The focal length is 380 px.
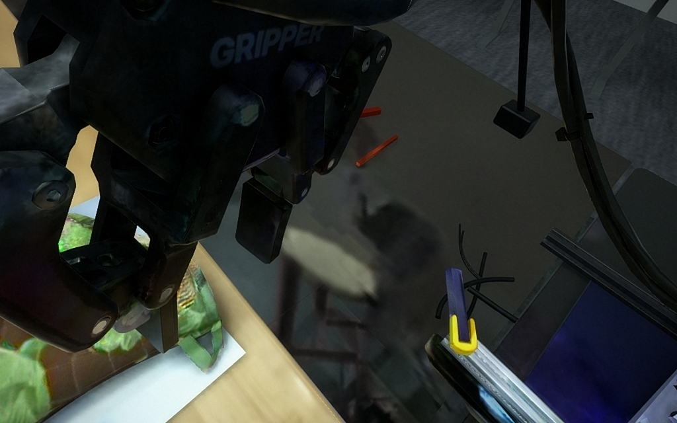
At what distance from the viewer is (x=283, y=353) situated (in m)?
0.30

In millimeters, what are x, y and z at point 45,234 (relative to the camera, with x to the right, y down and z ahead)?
(-48, 4, 62)

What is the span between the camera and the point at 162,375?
27.7 cm

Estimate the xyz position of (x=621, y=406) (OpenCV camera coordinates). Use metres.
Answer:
(0.330, 0.228, 0.443)

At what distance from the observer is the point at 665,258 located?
0.62 metres

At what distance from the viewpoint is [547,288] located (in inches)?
21.69

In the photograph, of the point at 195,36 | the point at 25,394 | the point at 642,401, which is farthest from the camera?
the point at 642,401

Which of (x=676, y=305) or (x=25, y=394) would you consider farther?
(x=25, y=394)

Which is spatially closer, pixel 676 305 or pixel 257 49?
pixel 257 49

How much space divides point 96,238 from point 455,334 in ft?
1.28

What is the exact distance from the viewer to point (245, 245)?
0.584 ft

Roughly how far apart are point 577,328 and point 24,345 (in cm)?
58.7

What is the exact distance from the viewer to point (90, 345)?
0.09 meters

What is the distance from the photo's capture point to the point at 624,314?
1.727 feet

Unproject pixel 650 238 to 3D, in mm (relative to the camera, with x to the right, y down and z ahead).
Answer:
(534, 46, 647)

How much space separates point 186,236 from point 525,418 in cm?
44.9

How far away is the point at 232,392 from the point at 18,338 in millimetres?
150

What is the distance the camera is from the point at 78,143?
41.4 cm

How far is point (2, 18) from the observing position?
0.55m

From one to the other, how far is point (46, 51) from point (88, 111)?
0.01 meters

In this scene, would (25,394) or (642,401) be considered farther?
(642,401)

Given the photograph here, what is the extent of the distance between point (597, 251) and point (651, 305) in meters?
0.12

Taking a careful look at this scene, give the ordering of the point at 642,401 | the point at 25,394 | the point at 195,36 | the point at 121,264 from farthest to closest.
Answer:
the point at 642,401 → the point at 25,394 → the point at 121,264 → the point at 195,36
